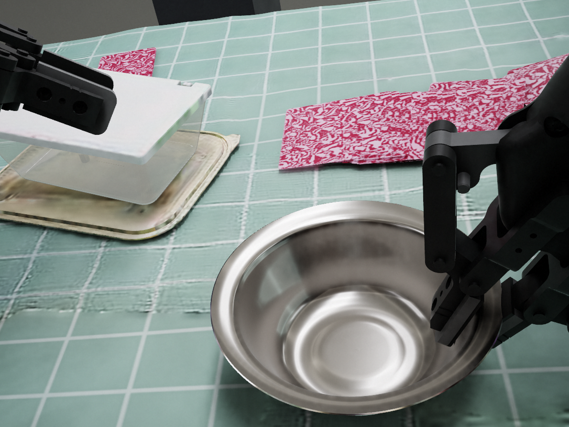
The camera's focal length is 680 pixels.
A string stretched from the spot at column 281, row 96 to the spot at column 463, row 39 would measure 0.172 m.
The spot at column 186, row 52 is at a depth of 0.673 m.
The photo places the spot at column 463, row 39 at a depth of 0.605 m.
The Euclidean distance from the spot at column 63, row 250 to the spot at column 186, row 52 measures 0.289 m.
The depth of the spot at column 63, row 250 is 0.455 m.
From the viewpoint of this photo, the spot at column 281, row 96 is 0.578 m away.
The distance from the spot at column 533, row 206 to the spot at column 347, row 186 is 0.220 m.
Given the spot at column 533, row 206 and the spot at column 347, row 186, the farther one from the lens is the spot at column 347, row 186.
